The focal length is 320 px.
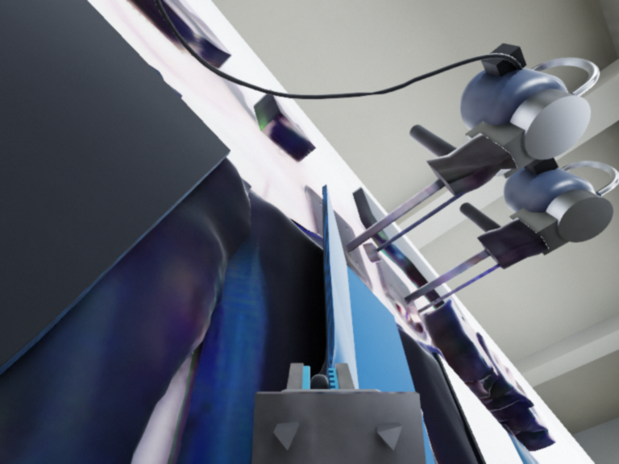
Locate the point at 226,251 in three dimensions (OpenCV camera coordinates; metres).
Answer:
(-0.071, 0.017, 0.280)

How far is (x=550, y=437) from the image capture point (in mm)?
812

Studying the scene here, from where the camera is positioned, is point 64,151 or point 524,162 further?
point 524,162

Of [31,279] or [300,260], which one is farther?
[300,260]

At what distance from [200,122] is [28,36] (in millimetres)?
162

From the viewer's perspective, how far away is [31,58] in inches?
8.22

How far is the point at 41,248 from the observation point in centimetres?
14.1

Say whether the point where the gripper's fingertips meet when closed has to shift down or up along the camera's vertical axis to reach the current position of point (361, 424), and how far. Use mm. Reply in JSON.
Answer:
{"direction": "up", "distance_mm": 42}

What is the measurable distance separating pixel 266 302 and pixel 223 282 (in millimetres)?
37

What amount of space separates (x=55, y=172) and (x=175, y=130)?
0.498 ft

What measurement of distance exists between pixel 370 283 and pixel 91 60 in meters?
0.54

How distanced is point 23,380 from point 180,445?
80mm

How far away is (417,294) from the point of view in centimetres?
75.1

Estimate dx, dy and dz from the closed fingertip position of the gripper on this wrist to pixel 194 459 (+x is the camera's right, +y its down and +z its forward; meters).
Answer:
(-0.060, 0.038, 0.006)

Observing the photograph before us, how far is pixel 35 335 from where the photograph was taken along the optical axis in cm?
12.1

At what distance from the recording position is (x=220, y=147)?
369 mm

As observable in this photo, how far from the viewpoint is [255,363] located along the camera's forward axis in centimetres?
21.1

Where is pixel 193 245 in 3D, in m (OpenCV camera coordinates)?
(-0.084, 0.010, 0.233)

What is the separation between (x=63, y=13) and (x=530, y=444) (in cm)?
116.6

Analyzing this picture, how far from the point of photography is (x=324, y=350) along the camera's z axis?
0.920 feet

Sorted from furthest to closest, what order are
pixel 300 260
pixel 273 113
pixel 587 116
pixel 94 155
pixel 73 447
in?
pixel 273 113 > pixel 587 116 > pixel 300 260 > pixel 94 155 > pixel 73 447

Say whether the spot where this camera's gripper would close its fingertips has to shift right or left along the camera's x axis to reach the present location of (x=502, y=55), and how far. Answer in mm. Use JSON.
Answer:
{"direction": "right", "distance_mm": 289}

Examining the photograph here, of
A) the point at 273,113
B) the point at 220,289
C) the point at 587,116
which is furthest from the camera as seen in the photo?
the point at 273,113

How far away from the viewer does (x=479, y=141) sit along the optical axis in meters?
0.52

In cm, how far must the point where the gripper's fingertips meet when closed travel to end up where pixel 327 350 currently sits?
3.5

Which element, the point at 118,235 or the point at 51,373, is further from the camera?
the point at 118,235

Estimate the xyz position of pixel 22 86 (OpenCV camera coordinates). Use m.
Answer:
(-0.166, -0.084, 0.188)
